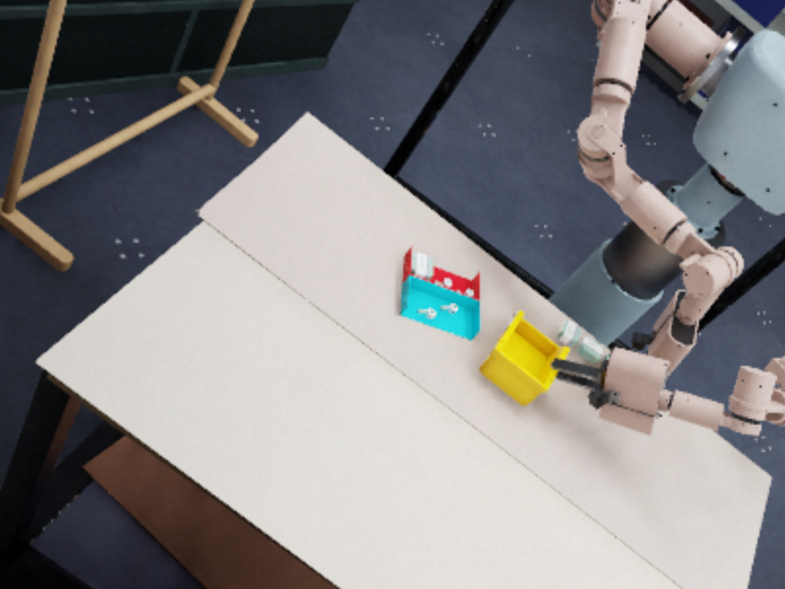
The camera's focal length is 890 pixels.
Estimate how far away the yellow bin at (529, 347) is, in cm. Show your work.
Real size ≈ 12.0 cm
Opposite edges: (497, 339), (551, 382)
Size in pixels = √((551 − 497)² + (382 − 339)²) = 69 px
Distance = focal length × real size ÷ size in pixels = 890 × 12.0 ÷ 69 = 154.8 cm
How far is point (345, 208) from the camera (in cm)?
162.2
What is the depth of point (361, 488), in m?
1.302
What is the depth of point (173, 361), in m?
1.260
